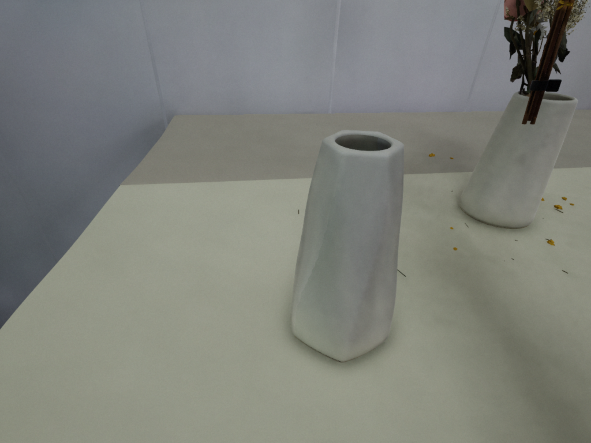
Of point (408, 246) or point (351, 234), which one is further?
point (408, 246)

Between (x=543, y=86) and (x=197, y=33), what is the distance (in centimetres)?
70.7

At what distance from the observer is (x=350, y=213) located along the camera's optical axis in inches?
6.17

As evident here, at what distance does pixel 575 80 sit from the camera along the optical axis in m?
0.829

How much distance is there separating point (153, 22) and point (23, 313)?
650 mm

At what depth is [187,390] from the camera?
19.0 cm

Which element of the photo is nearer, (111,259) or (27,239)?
(111,259)

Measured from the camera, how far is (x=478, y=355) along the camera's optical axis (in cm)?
21.5

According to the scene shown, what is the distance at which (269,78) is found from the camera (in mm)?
731

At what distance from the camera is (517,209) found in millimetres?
335

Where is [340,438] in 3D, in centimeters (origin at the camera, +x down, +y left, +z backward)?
(12.3, -2.5, -17.0)

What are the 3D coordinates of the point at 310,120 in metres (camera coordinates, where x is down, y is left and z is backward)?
(-0.247, -0.036, -0.730)

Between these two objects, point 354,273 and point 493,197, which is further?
point 493,197

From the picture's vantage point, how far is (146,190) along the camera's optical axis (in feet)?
1.356

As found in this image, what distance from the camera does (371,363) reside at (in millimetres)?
208

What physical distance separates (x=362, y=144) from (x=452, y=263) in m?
0.188

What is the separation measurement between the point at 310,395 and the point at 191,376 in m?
0.079
